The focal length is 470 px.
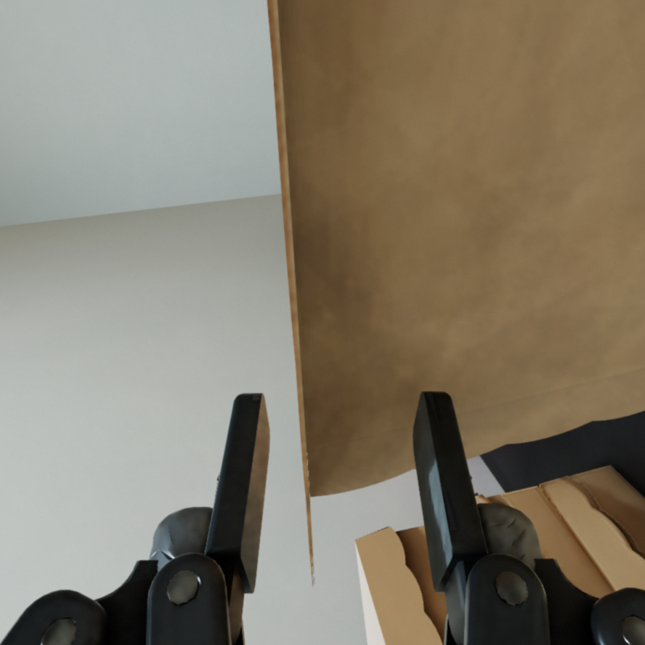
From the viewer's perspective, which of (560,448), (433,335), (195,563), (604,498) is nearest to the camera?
(195,563)

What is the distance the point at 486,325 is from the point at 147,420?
3.064 feet

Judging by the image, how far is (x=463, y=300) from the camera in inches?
5.02

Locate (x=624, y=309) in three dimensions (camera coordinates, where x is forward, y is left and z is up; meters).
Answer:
(0.151, -0.099, 0.004)

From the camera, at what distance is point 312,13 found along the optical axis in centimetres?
7.3

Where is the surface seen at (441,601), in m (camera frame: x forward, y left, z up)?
(0.359, -0.092, -0.216)

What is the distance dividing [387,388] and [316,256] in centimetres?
5.8

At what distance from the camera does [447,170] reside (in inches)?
3.89

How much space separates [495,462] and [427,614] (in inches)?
14.62

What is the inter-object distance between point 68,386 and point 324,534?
0.752 m

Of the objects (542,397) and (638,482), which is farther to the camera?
(638,482)

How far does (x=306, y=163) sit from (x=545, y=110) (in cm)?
5.1

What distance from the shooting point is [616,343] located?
16.4cm

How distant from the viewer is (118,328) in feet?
4.505

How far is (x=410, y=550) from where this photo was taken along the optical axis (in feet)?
1.328

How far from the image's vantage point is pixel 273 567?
2.072 ft

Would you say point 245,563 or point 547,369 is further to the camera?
point 547,369

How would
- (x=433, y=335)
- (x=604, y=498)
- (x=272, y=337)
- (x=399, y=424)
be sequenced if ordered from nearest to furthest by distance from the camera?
(x=433, y=335), (x=399, y=424), (x=604, y=498), (x=272, y=337)

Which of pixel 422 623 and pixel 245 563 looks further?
pixel 422 623

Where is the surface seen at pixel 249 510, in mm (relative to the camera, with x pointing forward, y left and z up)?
(93, 14, -37)

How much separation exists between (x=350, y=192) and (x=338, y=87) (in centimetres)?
2.1

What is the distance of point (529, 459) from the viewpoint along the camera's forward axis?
1.918ft

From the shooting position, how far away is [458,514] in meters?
0.087
